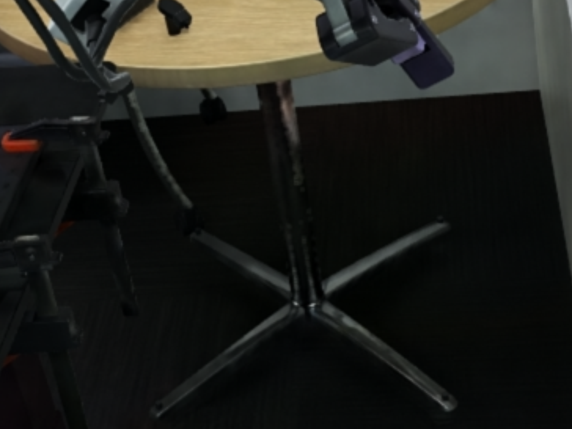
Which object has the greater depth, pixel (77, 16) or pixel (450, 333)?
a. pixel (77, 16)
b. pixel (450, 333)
b
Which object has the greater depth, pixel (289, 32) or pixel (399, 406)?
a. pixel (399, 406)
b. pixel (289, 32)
a
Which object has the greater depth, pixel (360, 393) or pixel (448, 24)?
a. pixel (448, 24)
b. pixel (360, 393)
b
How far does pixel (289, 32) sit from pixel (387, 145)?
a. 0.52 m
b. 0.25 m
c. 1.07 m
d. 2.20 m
c
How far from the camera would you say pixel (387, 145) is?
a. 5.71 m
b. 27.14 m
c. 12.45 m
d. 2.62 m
d
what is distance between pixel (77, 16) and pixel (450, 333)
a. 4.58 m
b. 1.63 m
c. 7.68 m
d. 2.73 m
b
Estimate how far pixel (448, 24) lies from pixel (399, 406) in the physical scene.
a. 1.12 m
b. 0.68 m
b
